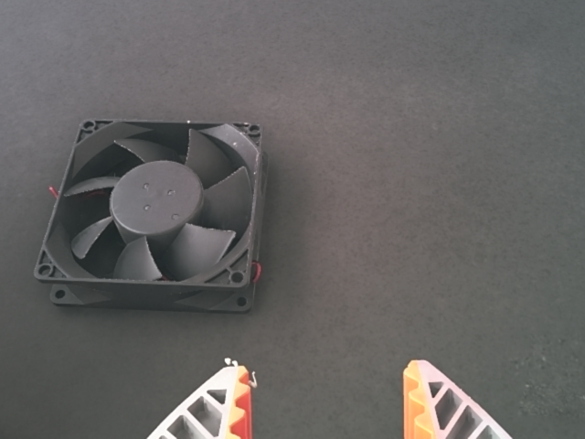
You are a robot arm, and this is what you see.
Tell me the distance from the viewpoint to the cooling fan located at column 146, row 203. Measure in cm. That's 30.0cm.
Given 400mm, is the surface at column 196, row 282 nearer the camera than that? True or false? True.
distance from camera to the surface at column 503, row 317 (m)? Somewhere near 0.287m.
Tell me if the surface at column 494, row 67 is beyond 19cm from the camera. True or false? True.
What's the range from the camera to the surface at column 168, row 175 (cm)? Depth: 30.9cm.
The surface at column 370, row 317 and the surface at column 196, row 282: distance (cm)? Best guess: 7.7cm.
